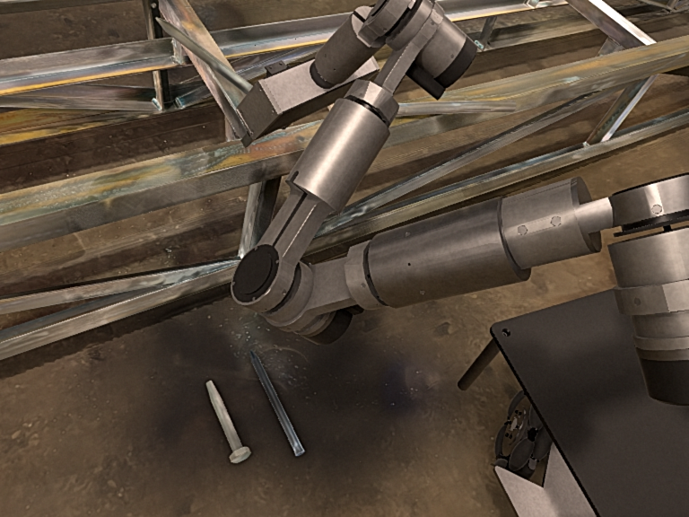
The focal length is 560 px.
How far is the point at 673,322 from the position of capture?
33.6 centimetres

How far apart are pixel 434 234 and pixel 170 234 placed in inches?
35.28

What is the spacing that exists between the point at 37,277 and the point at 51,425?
0.309 metres

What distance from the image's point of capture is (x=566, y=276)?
1.318 metres

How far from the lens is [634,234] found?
1.444 metres

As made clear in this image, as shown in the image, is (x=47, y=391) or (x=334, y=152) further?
(x=47, y=391)

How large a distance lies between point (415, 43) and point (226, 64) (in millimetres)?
549

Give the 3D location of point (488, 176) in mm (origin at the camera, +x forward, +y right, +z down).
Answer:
(1390, 360, -205)

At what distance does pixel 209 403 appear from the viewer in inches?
39.26

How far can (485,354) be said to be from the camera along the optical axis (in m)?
0.835

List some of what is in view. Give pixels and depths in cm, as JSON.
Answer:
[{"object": "blue-grey metal rod", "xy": [281, 410], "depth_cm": 99.5}, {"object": "off-white hex bolt", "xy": [236, 456], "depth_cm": 92.1}]

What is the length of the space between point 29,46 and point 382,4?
1.362 m

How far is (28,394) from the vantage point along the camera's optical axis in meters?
0.954

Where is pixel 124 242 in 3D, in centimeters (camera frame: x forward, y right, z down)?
(116.9, -46.2, -3.3)

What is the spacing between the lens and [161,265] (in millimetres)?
1151

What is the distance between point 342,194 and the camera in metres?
0.498

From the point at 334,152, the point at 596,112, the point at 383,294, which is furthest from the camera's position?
the point at 596,112

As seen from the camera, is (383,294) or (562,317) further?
(562,317)
